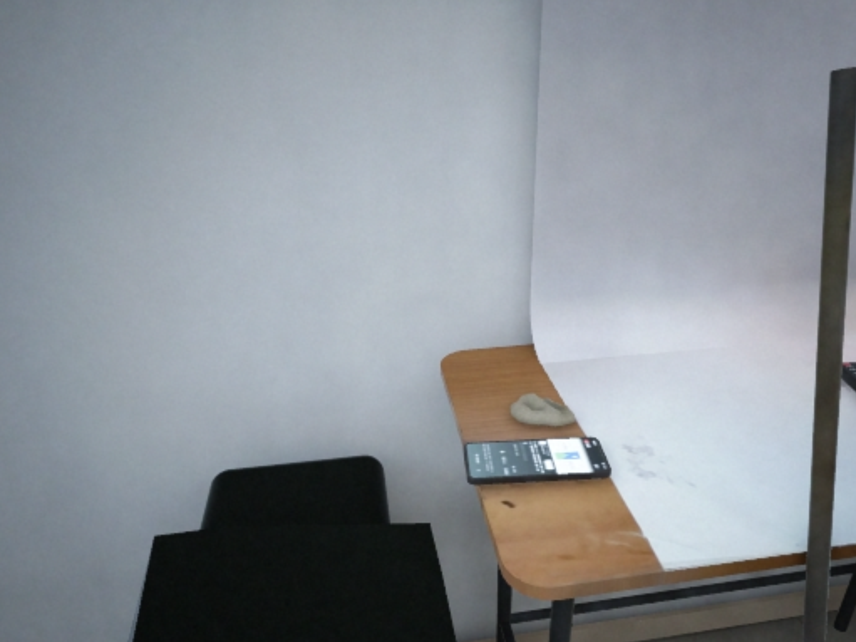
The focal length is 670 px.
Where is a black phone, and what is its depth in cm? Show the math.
Location: (478, 465)
Endpoints: (464, 464), (606, 457)
Apparent size = sqrt((606 - 464)^2 + (464 - 457)^2) = 142 px
Actual size: about 16.2 cm
Distance = focal length * actual size / apparent size = 670 * 16.2 / 142 = 76.4 cm
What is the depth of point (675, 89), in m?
0.900
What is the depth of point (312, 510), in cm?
92.0
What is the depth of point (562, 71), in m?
0.863
